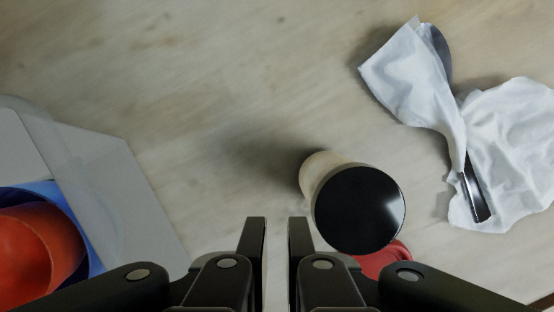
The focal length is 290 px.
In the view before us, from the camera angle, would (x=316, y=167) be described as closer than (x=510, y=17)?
Yes

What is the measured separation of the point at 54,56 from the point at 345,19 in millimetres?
247

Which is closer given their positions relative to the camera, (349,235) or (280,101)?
(349,235)

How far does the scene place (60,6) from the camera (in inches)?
9.44

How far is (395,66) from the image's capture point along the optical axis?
9.09 inches

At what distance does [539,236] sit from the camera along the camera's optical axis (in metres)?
0.271

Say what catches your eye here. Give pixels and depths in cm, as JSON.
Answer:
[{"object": "dark utensil", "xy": [471, 186], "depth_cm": 25.6}, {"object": "spice bottle", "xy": [312, 163], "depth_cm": 22.0}, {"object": "white napkin", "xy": [507, 121], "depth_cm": 25.3}]

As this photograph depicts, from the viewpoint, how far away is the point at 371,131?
0.257 metres

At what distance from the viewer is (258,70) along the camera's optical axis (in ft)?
0.816

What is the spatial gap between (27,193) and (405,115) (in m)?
0.318

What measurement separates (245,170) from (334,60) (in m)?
0.122

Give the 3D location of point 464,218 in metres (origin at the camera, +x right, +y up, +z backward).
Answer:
(0.169, -0.056, -0.261)

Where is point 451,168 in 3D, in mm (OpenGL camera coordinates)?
(156, -11, -258)

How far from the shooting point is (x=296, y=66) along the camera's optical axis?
9.81 inches

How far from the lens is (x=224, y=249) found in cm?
26.6

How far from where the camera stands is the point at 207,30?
24.4cm

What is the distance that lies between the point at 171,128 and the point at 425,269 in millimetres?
231
